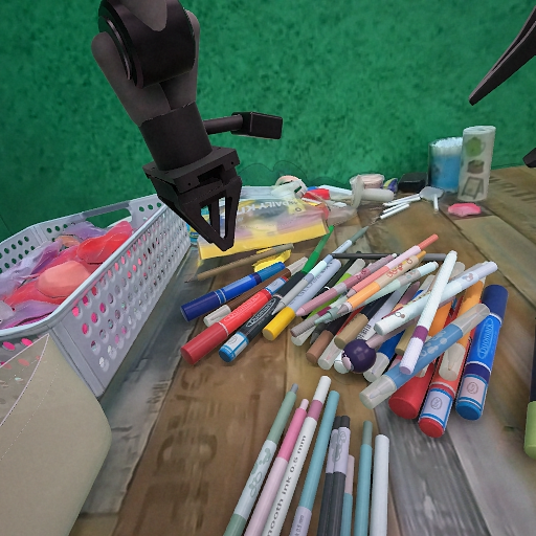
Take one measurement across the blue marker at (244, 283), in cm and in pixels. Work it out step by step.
Actual size ≈ 13.6 cm
Edges: (182, 315), (283, 264)
Size in pixels = √((283 − 182)² + (315 − 264)²) = 113 px
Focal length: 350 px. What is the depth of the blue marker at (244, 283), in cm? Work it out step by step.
Depth = focal length × actual size / size in pixels = 350 × 13.6 / 113 = 42.1 cm
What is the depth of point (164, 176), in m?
0.31
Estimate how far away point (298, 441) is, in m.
0.23
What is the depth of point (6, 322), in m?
0.34
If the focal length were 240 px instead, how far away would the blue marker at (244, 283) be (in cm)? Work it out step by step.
Depth = focal length × actual size / size in pixels = 240 × 13.6 / 113 = 28.9 cm
